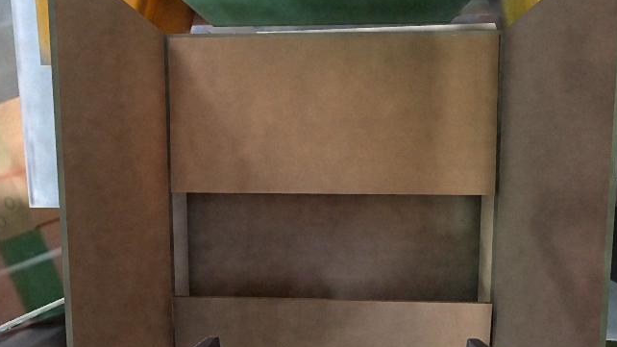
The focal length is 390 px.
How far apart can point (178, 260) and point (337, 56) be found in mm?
150

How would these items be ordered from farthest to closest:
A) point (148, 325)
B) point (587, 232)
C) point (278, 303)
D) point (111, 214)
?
point (278, 303) → point (148, 325) → point (111, 214) → point (587, 232)

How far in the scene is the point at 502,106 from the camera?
206mm

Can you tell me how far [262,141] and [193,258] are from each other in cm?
9.0

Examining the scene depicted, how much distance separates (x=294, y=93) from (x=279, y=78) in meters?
0.012

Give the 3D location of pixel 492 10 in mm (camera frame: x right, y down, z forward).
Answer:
(134, -118, 281)

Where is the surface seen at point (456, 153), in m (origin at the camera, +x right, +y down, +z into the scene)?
(0.080, -0.011, 0.207)

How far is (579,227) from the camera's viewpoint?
13.2cm

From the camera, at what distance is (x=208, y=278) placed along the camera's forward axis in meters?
0.247

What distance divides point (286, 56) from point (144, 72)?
72 mm

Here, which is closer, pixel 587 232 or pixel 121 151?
pixel 587 232

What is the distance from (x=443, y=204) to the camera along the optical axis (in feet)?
0.756

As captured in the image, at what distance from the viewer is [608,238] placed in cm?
11.7

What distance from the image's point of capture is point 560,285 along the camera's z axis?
14.2 cm

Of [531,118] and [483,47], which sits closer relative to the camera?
[531,118]

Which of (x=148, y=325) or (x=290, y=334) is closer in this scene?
(x=148, y=325)

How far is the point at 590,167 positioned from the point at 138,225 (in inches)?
7.38

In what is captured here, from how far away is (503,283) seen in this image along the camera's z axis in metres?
0.198

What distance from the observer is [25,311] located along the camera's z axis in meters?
0.816

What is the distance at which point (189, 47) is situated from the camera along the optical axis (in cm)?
22.1

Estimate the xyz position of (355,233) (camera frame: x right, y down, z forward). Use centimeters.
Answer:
(2.9, 3.7, 23.6)

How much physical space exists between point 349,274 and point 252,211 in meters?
0.072

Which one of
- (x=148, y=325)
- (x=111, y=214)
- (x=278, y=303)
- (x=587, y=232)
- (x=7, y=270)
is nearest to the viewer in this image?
(x=587, y=232)
